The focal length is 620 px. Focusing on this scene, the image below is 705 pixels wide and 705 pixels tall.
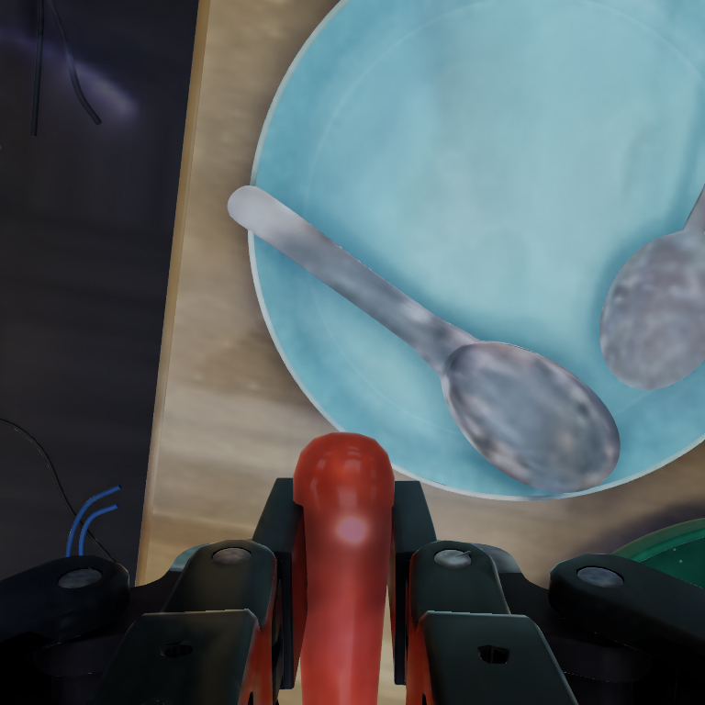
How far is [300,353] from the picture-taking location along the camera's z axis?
0.220 metres

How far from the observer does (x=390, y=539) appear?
0.379 feet

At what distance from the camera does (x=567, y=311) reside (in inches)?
8.85

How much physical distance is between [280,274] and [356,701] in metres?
0.139

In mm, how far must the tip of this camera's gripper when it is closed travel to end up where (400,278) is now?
114

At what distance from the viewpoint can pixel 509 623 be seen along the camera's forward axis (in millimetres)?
60

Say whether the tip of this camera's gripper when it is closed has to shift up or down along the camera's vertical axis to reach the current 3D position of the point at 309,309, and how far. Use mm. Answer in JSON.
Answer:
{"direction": "up", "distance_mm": 52}

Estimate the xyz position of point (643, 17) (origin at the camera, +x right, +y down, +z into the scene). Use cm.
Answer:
(9.5, -10.9, 20.4)

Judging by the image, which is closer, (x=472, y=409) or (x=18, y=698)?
(x=18, y=698)

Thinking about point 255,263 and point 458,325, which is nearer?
point 255,263

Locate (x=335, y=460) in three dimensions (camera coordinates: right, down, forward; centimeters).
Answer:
(-0.3, 1.9, 10.9)

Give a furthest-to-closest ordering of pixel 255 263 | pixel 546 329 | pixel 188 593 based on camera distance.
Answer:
pixel 546 329, pixel 255 263, pixel 188 593

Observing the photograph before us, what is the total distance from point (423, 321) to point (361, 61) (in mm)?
89

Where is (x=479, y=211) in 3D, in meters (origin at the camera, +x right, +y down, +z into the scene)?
(0.044, -0.049, 0.218)

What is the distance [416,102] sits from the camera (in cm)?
21.1

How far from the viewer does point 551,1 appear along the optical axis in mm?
204

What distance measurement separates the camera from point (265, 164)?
0.201 meters

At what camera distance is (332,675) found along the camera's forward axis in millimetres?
119

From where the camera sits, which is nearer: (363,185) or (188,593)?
(188,593)

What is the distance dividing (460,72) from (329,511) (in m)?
0.162

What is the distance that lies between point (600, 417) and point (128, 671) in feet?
0.632

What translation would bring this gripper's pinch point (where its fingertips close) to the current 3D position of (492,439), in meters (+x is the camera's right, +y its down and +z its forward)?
(0.053, -0.004, 0.101)

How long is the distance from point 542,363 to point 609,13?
11.7cm

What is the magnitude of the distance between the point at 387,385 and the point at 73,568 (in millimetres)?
161

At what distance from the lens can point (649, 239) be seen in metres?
0.219

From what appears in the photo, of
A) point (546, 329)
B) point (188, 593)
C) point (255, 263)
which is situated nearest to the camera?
point (188, 593)

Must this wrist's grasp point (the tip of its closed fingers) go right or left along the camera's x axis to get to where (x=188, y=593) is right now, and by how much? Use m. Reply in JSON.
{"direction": "left", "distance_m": 0.018}
